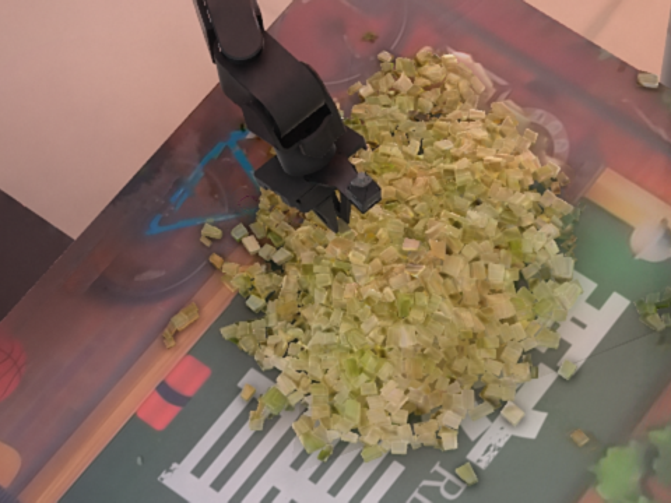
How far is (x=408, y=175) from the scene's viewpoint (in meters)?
2.494

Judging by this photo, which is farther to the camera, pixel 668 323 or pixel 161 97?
pixel 161 97

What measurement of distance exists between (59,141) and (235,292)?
1.035 meters

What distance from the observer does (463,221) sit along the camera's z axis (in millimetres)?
2442

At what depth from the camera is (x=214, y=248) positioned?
2499mm

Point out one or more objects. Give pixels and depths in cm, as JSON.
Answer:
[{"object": "small vegetable scraps", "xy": [189, 317], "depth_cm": 245.8}]

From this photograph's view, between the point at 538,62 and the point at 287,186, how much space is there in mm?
397

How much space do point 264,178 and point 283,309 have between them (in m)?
0.165

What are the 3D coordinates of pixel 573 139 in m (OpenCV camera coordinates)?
(0.256, -0.121, 2.534)

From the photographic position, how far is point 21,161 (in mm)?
3432

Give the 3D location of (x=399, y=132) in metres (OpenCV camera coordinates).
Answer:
(0.068, -0.129, 2.543)

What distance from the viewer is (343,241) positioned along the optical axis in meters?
2.454

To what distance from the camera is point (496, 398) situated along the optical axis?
94.23 inches

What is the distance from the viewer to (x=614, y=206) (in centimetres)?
249.3

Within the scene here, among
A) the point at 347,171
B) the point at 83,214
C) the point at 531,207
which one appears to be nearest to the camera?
the point at 347,171

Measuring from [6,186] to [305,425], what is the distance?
114.9 cm

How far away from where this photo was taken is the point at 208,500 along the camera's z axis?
2365 millimetres

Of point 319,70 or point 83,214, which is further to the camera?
point 83,214
